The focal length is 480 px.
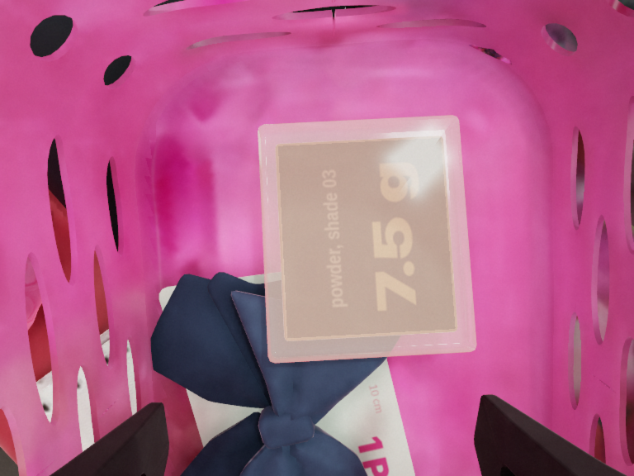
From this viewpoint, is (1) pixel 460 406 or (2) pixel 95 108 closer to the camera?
(2) pixel 95 108

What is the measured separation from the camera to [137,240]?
15.8cm

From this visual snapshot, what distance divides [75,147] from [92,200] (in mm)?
15

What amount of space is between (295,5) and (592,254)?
0.340 ft

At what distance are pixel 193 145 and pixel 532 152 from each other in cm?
11.4

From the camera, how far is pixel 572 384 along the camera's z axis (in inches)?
5.93

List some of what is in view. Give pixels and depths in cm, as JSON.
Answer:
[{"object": "small beige package", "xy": [352, 231], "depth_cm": 14.4}]

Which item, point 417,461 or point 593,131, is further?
point 417,461

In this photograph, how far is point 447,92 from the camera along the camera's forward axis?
0.522ft

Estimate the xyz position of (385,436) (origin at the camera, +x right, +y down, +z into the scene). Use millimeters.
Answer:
(24, 71, 171)

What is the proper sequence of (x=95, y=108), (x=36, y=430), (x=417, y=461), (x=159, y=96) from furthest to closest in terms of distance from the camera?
(x=417, y=461) → (x=159, y=96) → (x=95, y=108) → (x=36, y=430)

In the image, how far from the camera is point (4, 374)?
0.10 m

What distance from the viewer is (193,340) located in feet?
0.54

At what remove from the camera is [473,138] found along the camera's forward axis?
16.1 cm

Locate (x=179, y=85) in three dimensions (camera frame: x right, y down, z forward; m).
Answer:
(-0.045, -0.050, 0.157)

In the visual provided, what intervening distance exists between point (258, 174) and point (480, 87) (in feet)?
0.26

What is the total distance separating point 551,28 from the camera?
0.14 metres

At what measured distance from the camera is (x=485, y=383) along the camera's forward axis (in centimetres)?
17.1
